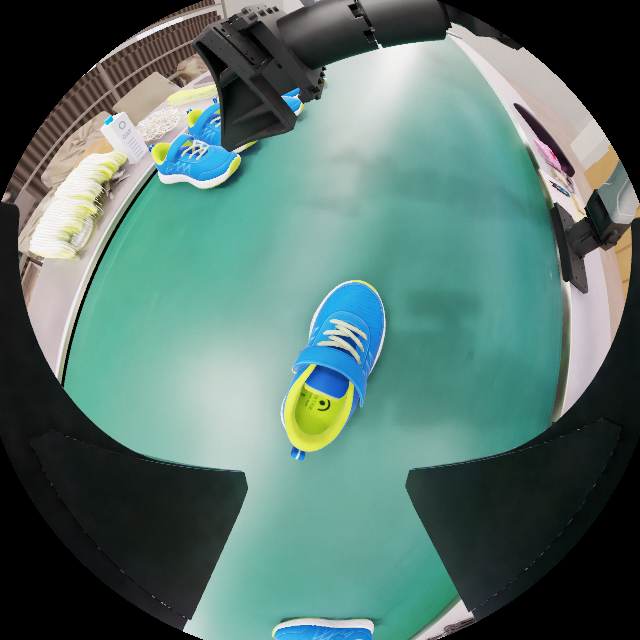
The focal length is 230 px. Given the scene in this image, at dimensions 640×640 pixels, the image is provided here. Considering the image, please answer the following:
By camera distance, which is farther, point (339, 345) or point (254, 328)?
point (254, 328)

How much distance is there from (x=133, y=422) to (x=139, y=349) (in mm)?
99

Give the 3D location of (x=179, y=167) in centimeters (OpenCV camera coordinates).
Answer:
(-20.7, -22.5, 25.1)

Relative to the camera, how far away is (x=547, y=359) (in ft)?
0.796

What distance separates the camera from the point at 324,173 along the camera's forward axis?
0.968 ft

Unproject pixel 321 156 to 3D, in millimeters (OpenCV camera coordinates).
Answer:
(2, -254, 304)

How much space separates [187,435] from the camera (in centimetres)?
22.0

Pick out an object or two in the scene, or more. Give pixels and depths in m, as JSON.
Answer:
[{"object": "white drink carton", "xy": [132, 139], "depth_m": 0.239}]

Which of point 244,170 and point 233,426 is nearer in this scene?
point 233,426

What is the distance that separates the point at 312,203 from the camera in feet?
0.926

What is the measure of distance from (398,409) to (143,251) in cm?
40.0

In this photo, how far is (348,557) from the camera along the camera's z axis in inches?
7.39

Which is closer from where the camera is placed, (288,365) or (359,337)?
(359,337)

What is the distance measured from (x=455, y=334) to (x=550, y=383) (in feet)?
0.728

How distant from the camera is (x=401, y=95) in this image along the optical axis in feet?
1.220

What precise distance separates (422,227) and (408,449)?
0.278 m

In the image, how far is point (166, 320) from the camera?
0.812 ft

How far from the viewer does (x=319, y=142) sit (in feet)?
1.024
